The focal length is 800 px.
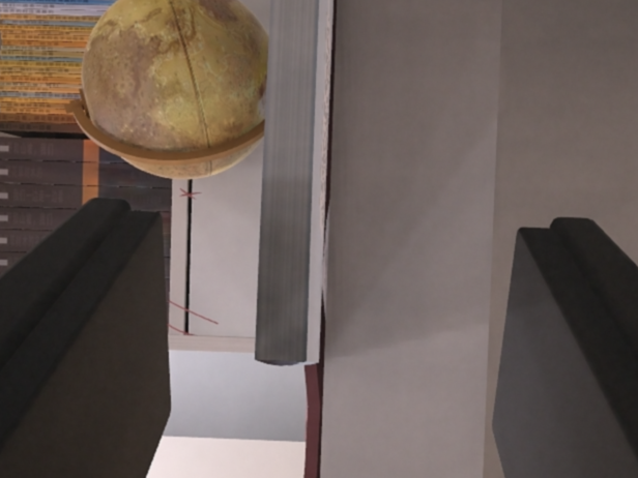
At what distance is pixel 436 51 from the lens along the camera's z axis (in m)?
0.135

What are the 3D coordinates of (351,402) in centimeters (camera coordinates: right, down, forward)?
(0.6, 2.8, 13.7)

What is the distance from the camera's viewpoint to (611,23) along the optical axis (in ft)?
0.613

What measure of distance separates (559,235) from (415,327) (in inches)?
2.71

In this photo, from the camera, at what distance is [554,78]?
188 millimetres

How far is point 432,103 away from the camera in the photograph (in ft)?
0.445

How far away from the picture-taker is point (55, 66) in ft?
3.196

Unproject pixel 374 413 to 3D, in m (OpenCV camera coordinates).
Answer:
(0.010, 0.030, 0.137)

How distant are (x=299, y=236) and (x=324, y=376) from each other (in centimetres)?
6.4

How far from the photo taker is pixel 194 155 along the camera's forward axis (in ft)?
2.548

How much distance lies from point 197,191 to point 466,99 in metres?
0.838

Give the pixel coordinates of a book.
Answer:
[288,260]

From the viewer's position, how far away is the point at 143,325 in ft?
0.226

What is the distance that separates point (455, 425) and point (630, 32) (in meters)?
0.107

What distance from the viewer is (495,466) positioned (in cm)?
19.1

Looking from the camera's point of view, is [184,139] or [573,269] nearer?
[573,269]

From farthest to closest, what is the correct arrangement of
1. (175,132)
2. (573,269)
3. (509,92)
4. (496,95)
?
(175,132)
(509,92)
(496,95)
(573,269)

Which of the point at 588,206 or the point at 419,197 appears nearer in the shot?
the point at 419,197
